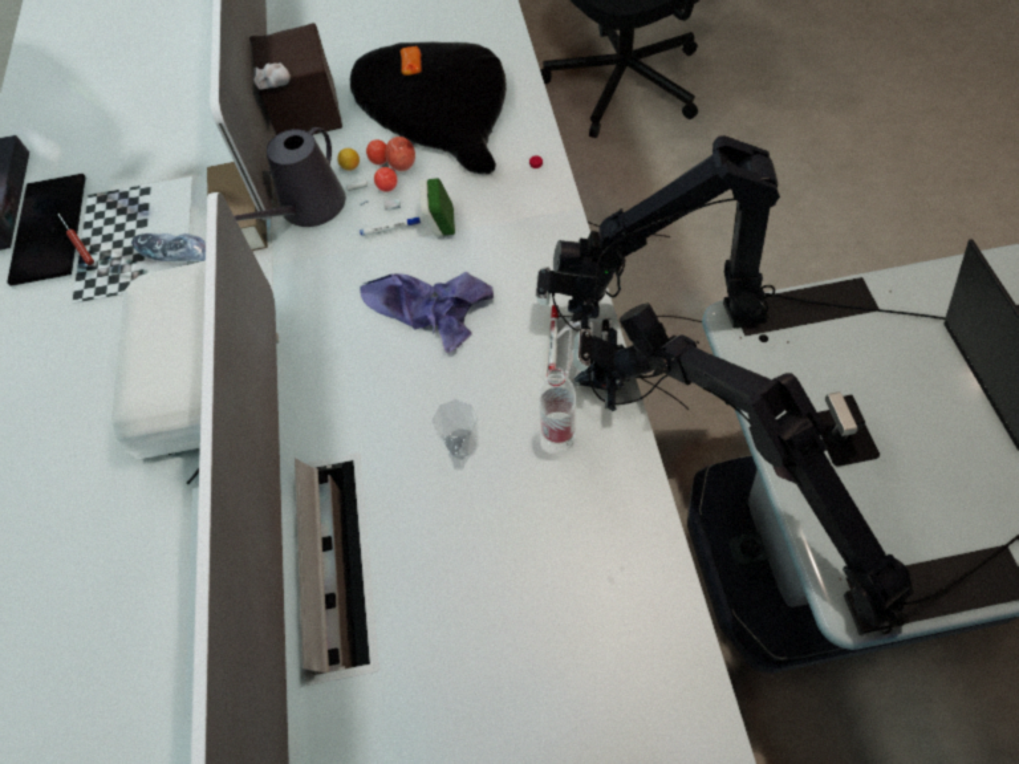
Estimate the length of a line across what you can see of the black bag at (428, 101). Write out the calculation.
True size ~ 38.7 cm
Opposite edges: (350, 90), (501, 112)
Size in pixels = sqrt((501 - 350)**2 + (112 - 90)**2) = 153 px
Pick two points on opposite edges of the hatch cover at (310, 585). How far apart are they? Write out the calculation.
True size ~ 36.7 cm
Opposite edges: (304, 463), (315, 671)
Size in pixels = sqrt((315 - 304)**2 + (671 - 463)**2) = 208 px
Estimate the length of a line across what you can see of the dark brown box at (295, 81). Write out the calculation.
True size ~ 18.2 cm
Opposite edges: (258, 90), (331, 74)
Size in pixels = sqrt((331 - 258)**2 + (90 - 74)**2) = 75 px
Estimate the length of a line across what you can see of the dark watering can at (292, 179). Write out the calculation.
True size ~ 20.5 cm
Opposite edges: (289, 222), (297, 130)
Size in pixels = sqrt((297 - 289)**2 + (222 - 130)**2) = 92 px
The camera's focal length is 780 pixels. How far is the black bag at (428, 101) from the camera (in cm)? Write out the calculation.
Depth = focal length * true size / size in pixels = 780 * 38.7 / 153 = 197.3 cm
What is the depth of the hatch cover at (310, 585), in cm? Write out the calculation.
Depth = focal length * true size / size in pixels = 780 * 36.7 / 208 = 137.6 cm
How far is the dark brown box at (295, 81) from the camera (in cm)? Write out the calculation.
Depth = focal length * true size / size in pixels = 780 * 18.2 / 75 = 189.3 cm
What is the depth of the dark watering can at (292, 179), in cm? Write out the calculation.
Depth = focal length * true size / size in pixels = 780 * 20.5 / 92 = 173.8 cm
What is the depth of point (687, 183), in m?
1.24
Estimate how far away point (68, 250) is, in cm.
177.3
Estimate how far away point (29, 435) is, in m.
1.54
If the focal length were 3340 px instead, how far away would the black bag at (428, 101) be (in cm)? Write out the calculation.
Depth = focal length * true size / size in pixels = 3340 * 38.7 / 153 = 844.8 cm
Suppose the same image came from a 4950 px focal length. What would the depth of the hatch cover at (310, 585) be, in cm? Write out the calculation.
Depth = focal length * true size / size in pixels = 4950 * 36.7 / 208 = 873.4 cm
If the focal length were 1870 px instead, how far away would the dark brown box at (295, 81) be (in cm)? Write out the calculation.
Depth = focal length * true size / size in pixels = 1870 * 18.2 / 75 = 453.8 cm
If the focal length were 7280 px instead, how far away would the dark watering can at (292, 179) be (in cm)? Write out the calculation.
Depth = focal length * true size / size in pixels = 7280 * 20.5 / 92 = 1622.2 cm
